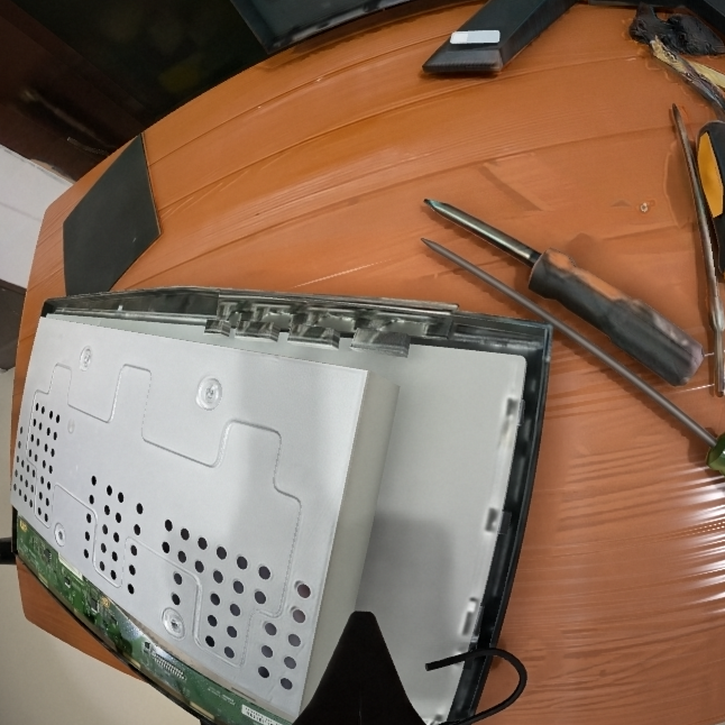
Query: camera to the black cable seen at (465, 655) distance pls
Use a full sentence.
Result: The camera sees the black cable seen at (465, 655) at a depth of 0.125 meters.
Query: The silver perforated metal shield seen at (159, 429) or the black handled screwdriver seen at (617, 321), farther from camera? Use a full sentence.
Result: Of the silver perforated metal shield seen at (159, 429) and the black handled screwdriver seen at (617, 321), the one with the larger depth is the silver perforated metal shield.
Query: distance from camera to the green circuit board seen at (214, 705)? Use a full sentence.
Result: The range from the camera to the green circuit board seen at (214, 705) is 0.166 meters.
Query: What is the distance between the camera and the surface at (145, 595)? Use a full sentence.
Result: The z-distance from the camera to the surface at (145, 595) is 0.155 meters.
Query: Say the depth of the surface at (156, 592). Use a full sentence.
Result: In this image, the depth of the surface at (156, 592) is roughly 0.153 meters.
